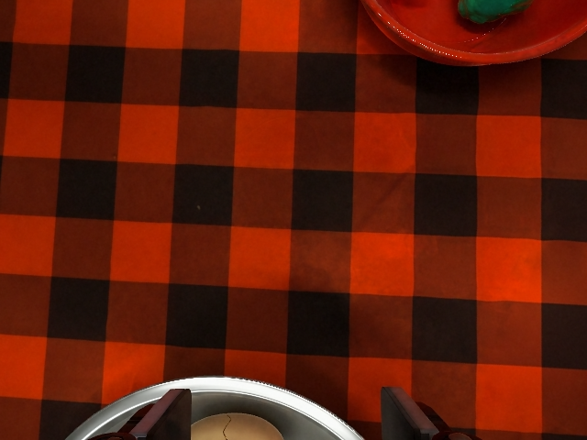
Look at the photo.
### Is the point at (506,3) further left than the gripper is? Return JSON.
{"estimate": false}

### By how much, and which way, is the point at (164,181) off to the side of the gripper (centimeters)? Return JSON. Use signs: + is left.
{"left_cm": 8.4}

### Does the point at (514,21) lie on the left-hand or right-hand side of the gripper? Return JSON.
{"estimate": "right"}

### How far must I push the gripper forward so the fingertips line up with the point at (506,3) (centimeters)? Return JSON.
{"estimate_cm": 7.6}

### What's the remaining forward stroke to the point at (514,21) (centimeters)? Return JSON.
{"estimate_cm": 10.4}

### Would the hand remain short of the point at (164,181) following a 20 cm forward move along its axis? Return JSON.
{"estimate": false}

